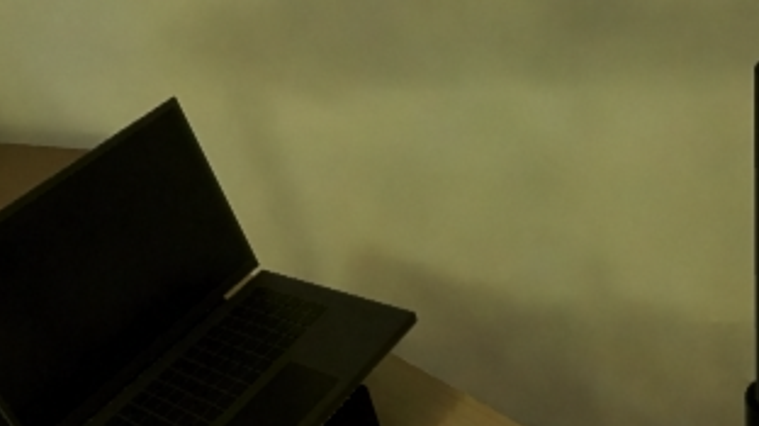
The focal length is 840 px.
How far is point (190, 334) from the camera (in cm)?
94.9
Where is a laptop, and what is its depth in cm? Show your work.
Location: (125, 247)
Opposite edges: (38, 185), (153, 357)
Size in pixels = √((153 − 38)² + (357 − 185)²) = 207 px
Actual size ≈ 22.5 cm
Distance from the camera = focal length × actual size ÷ size in pixels = 840 × 22.5 ÷ 207 = 91.3 cm
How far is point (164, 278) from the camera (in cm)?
92.9
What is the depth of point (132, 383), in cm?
90.5
